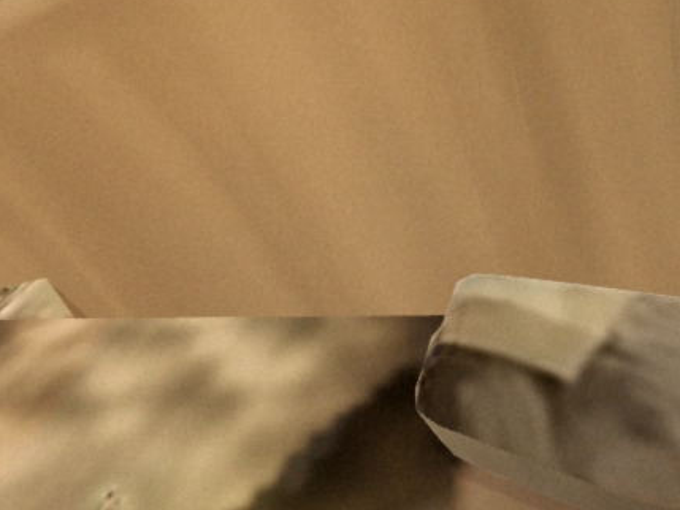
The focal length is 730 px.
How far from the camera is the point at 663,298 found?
0.17 m

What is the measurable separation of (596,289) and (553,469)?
0.06 metres

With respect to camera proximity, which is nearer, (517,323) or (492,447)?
(492,447)

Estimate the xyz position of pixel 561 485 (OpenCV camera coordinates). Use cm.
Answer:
(3.9, 4.1, 13.1)

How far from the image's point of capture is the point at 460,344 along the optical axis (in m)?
0.15

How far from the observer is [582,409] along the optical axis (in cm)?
13.4

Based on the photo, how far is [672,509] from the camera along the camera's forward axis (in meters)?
0.12

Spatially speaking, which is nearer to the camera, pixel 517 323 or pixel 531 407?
pixel 531 407

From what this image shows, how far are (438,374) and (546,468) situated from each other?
0.03m

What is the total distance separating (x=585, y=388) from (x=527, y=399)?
0.01 meters

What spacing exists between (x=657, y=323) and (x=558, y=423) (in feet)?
0.13

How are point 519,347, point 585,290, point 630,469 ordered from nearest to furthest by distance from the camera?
1. point 630,469
2. point 519,347
3. point 585,290

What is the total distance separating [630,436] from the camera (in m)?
0.13

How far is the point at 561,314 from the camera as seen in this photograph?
0.16 m

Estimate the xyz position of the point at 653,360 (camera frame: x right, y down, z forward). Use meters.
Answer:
(0.061, 0.021, 0.145)

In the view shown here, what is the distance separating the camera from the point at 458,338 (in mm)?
155

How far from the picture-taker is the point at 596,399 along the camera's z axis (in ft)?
0.44
